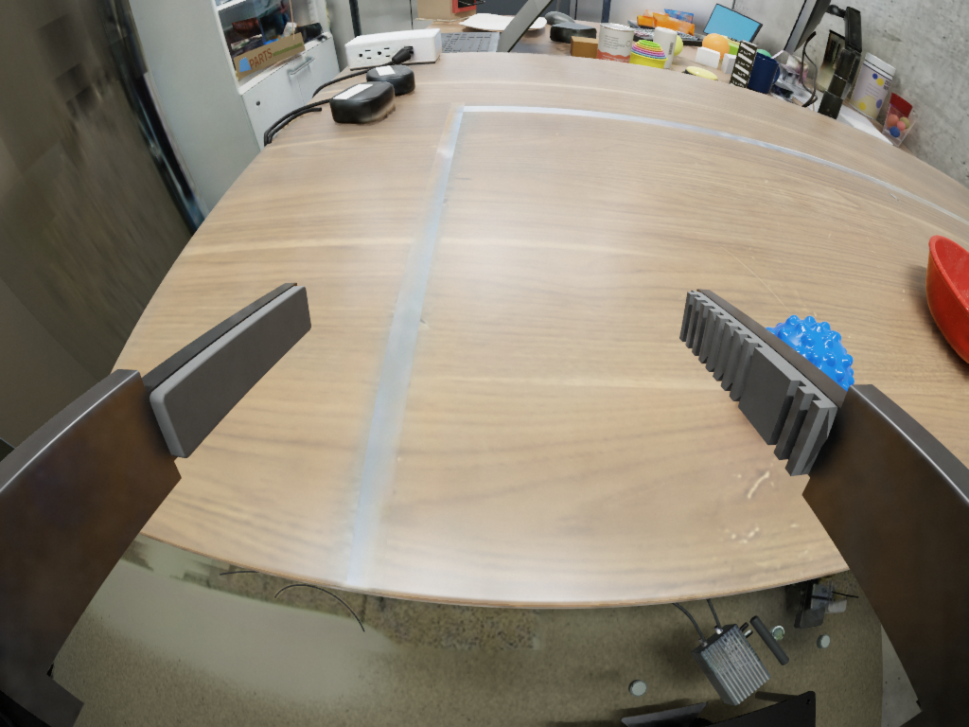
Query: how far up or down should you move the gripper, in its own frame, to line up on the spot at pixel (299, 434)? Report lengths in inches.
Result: Move the gripper 3.5 in down.
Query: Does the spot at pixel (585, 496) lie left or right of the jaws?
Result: I'd say right.
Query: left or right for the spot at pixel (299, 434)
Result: I'd say left.
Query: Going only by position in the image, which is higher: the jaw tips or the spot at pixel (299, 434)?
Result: In the image, the jaw tips appear higher than the spot at pixel (299, 434).
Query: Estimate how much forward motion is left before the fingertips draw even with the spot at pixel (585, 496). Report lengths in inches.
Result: Something like 1.8 in.
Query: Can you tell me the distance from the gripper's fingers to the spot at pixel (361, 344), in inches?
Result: 6.0 in.
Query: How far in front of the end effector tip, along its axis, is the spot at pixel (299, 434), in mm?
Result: 66 mm from the fingertips.
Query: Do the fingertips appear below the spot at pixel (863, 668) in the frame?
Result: No.
